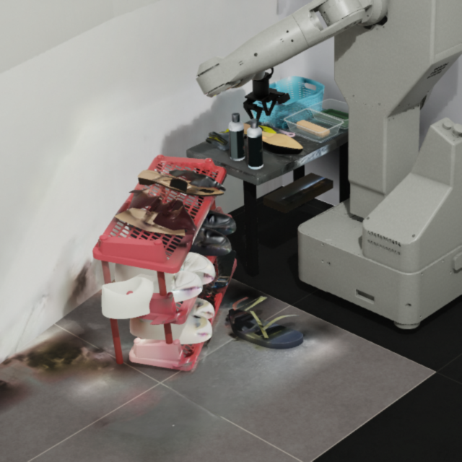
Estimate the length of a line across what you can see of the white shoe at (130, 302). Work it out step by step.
Actual size ≈ 11.8 cm
Opposite edges: (127, 280), (132, 317)
Size in pixels = √((132 − 127)² + (317 − 280)²) = 37 px
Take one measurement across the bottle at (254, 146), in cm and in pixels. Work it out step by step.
Actual size ≈ 14.3 cm
Opposite edges: (254, 128), (255, 169)
Size in pixels = √((255 − 254)² + (169 − 128)²) = 41 px
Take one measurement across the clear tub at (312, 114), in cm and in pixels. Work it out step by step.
Actual size ≈ 18.9 cm
Opposite edges: (288, 116), (336, 133)
Size in pixels = √((336 − 288)² + (133 − 116)²) = 51 px
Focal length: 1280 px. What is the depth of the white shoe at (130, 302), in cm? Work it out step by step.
Depth = focal length × actual size / size in pixels = 1280 × 11.8 / 37 = 408.2 cm
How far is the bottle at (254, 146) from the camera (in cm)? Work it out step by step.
Depth = focal length × actual size / size in pixels = 1280 × 14.3 / 41 = 446.4 cm
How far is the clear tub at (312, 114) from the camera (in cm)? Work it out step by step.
Depth = focal length × actual size / size in pixels = 1280 × 18.9 / 51 = 474.4 cm
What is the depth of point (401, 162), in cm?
415.5
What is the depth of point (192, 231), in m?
3.970
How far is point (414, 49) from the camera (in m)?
3.832
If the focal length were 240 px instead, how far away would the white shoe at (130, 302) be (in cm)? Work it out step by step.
Depth = focal length × actual size / size in pixels = 240 × 11.8 / 37 = 76.5 cm
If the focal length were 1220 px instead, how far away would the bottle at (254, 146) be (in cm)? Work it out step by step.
Depth = focal length × actual size / size in pixels = 1220 × 14.3 / 41 = 425.5 cm
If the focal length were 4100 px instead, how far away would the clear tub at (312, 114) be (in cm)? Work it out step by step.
Depth = focal length × actual size / size in pixels = 4100 × 18.9 / 51 = 1519.4 cm
